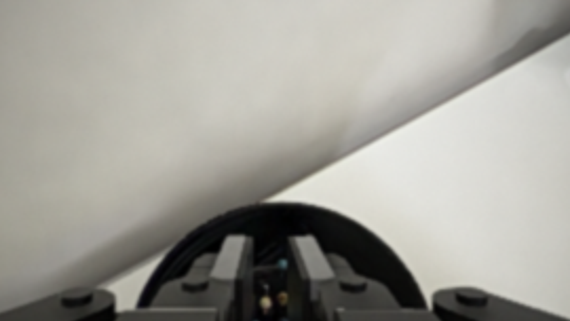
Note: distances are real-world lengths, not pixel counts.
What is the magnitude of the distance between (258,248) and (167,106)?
62 millimetres

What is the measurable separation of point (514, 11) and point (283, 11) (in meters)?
0.19

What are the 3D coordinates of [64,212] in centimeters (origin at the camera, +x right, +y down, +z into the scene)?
(-8.2, 1.9, 16.4)

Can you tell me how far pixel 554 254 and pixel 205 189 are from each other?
0.17 m

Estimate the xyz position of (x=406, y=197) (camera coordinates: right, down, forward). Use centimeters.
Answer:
(6.4, 1.9, 24.5)

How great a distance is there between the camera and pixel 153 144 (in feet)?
0.56

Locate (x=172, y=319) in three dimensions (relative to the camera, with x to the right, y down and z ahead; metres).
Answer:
(-0.014, 0.019, 0.056)

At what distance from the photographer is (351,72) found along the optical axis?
0.721ft

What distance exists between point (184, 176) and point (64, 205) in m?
0.05

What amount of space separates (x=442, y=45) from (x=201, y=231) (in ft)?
0.60

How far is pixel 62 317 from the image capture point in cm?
6.8

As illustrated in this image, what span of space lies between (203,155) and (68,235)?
0.06m

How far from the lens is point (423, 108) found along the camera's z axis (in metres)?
0.29

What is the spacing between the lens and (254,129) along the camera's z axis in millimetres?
202

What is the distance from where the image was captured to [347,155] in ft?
0.87

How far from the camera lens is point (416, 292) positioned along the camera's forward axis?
135mm

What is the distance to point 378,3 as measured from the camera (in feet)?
0.65

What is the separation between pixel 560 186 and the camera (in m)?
0.25
